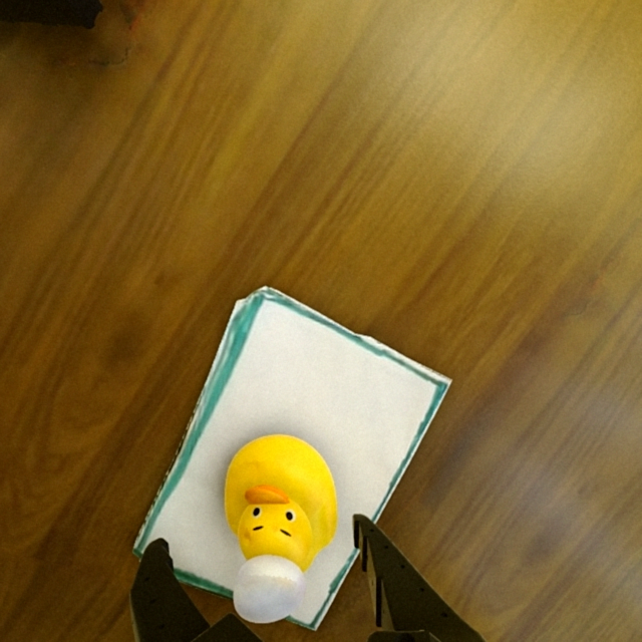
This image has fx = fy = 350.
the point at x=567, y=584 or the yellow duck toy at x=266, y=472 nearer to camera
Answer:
yellow duck toy at x=266, y=472
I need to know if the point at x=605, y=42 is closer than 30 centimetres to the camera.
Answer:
Yes.
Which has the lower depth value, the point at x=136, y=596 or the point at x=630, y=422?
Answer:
point at x=136, y=596
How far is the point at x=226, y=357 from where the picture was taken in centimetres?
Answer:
16
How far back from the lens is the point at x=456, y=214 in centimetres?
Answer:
16
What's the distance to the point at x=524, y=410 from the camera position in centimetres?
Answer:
17
